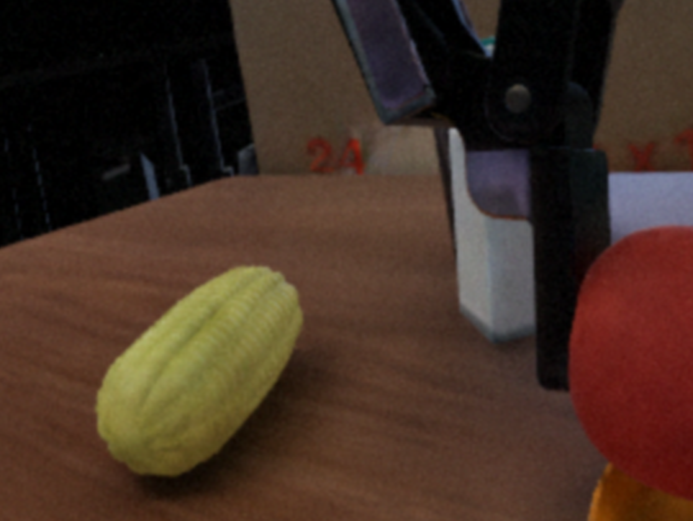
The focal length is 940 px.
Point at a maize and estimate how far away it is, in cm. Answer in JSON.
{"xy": [186, 378], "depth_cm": 20.0}
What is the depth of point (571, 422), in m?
0.195
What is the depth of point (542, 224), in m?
0.136
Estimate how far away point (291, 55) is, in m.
0.593
